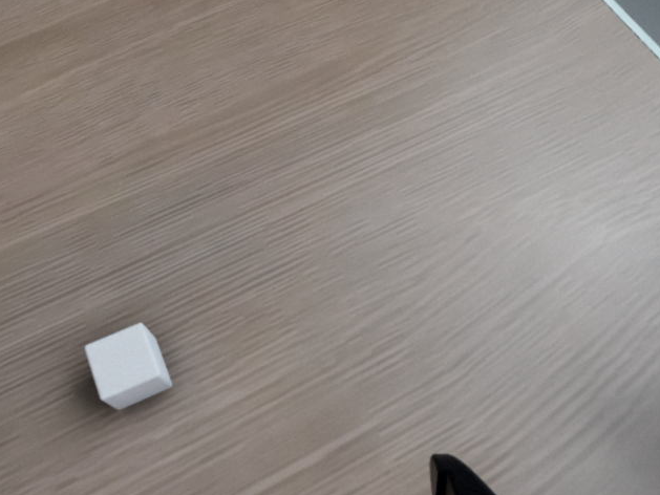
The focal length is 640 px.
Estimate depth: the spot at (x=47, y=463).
Approx. 0.212 m
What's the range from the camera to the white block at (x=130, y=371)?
Approx. 0.205 m
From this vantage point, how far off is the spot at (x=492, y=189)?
Approx. 0.255 m
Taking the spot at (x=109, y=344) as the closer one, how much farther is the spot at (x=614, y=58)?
Approx. 0.075 m
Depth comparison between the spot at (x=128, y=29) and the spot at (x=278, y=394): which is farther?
The spot at (x=128, y=29)
